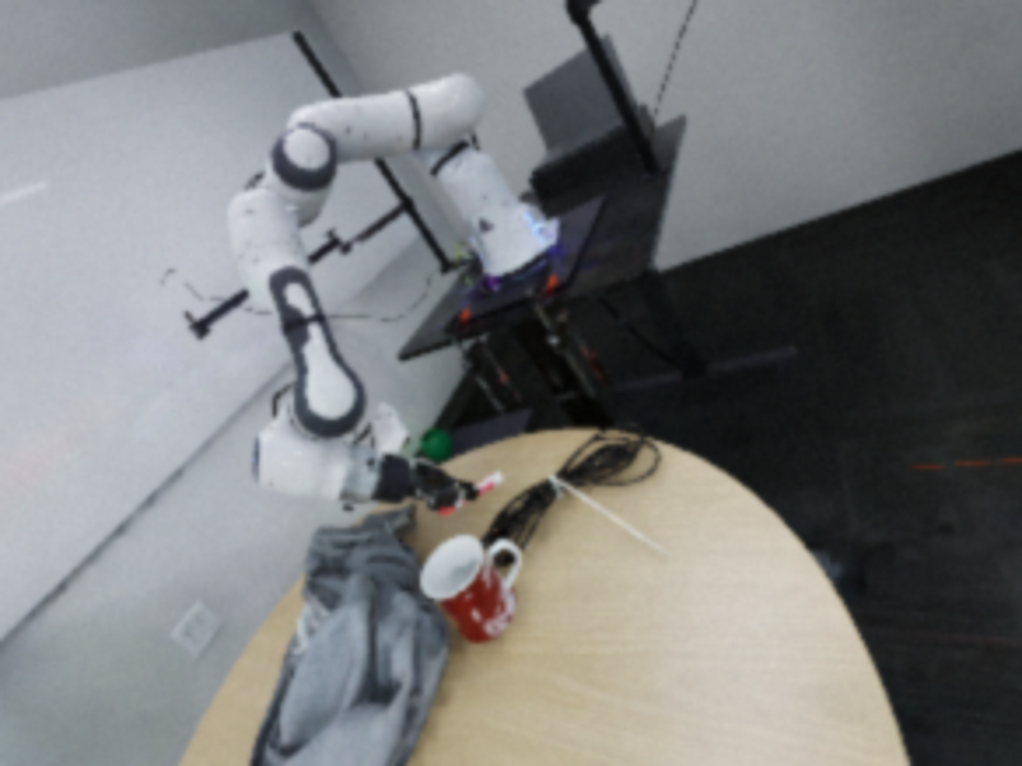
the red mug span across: 12 cm
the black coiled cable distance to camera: 78 cm
